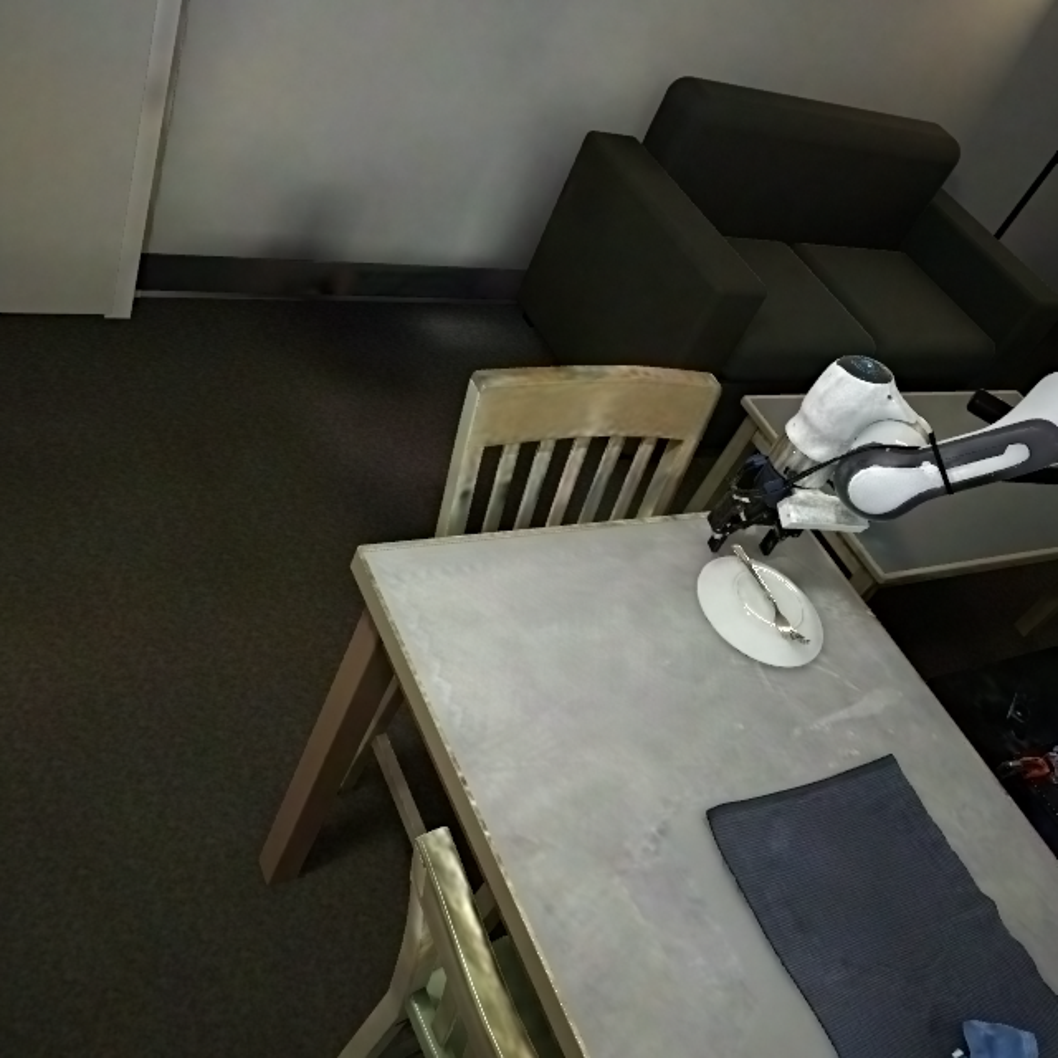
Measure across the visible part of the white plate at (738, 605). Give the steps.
True size ≈ 19.4 cm
Edges: (710, 562), (809, 661)
Size in the image = sqrt((809 - 710)^2 + (661 - 562)^2) = 140 px
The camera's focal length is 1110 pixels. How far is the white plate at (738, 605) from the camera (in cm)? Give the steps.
Distance = focal length * true size / size in the image = 1110 * 19.4 / 140 = 153.8 cm
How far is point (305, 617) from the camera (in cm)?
222.8
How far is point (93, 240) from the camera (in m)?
2.450
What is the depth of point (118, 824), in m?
1.798
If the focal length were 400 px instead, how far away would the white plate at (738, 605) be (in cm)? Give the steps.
Distance = focal length * true size / size in the image = 400 * 19.4 / 140 = 55.4 cm
